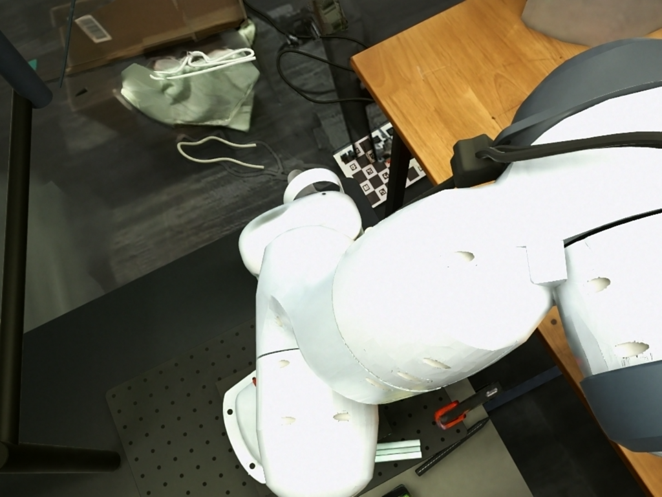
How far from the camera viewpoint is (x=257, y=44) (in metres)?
2.170

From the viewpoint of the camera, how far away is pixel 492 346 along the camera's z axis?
1.036 feet

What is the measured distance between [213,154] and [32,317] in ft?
2.460

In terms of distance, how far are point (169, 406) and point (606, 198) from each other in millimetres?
782

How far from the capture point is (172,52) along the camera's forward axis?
2.175 meters

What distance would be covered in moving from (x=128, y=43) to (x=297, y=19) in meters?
0.599

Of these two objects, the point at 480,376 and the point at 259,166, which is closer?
the point at 480,376

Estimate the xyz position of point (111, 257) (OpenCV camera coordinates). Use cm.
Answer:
(-68.4, 2.7, 192.2)

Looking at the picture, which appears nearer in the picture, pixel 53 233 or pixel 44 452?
pixel 44 452

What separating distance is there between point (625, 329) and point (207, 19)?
214.3 centimetres

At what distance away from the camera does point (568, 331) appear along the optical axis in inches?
12.70

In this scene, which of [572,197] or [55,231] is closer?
[572,197]

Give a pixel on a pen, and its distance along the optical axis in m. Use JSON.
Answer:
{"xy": [477, 428], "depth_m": 0.900}

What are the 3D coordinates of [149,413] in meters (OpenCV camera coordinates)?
(-0.272, 0.248, 0.926)

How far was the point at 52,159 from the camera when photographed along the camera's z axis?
204.9cm

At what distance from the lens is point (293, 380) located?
0.513 m

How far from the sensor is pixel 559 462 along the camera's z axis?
5.460ft

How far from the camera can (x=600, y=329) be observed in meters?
0.293
